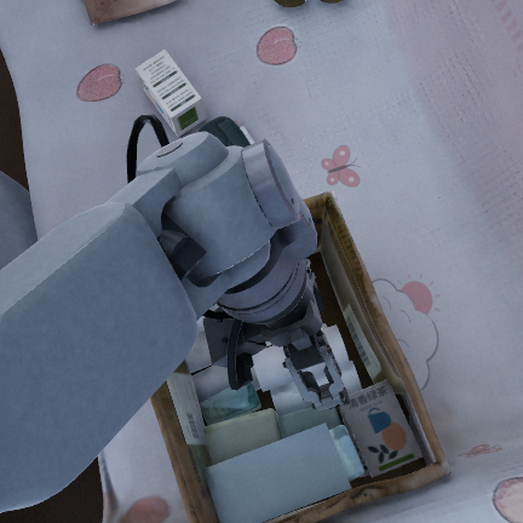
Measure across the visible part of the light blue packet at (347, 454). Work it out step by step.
Real span ≈ 5.5 cm
Endpoints: (336, 426), (357, 477)
Apparent span = √((357 − 336)² + (477 − 426)²) = 55 px
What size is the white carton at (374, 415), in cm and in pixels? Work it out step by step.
Real span ≈ 8.7 cm
Endpoints: (363, 388), (397, 467)
Apparent span = √((397 − 363)² + (467 − 388)²) = 86 px
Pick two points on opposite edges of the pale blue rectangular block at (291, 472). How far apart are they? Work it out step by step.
Real span ≈ 13.7 cm
Endpoints: (214, 502), (338, 455)
Apparent span = √((338 − 214)² + (502 − 455)²) = 133 px
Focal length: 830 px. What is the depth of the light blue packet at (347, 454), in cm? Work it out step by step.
Depth = focal length × real span ÷ apparent span = 830 × 5.5 ÷ 55 = 83.0 cm
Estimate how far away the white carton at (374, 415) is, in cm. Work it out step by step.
Depth = focal length × real span ÷ apparent span = 830 × 8.7 ÷ 86 = 84.0 cm
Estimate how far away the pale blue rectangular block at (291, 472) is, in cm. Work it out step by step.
Depth = focal length × real span ÷ apparent span = 830 × 13.7 ÷ 133 = 85.5 cm
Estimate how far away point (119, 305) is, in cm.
44.1
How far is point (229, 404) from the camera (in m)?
0.940
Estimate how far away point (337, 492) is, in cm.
83.4
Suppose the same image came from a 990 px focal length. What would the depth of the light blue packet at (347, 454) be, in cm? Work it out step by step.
Depth = focal length × real span ÷ apparent span = 990 × 5.5 ÷ 55 = 99.0 cm
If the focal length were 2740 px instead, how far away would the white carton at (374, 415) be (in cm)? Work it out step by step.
Depth = focal length × real span ÷ apparent span = 2740 × 8.7 ÷ 86 = 277.2 cm
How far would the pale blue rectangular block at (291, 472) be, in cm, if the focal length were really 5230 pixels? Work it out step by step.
Depth = focal length × real span ÷ apparent span = 5230 × 13.7 ÷ 133 = 538.7 cm
